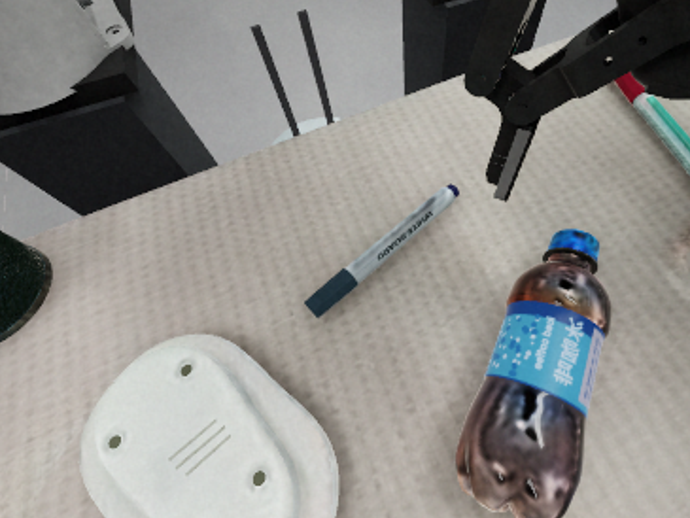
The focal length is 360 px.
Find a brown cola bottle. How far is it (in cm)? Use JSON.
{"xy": [547, 337], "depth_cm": 17.8}
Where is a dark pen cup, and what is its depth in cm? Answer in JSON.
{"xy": [0, 309], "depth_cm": 23.4}
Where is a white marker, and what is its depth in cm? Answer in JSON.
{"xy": [418, 220], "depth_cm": 25.9}
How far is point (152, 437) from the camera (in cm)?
18.9
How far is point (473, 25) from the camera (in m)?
0.440
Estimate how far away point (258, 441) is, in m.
0.186
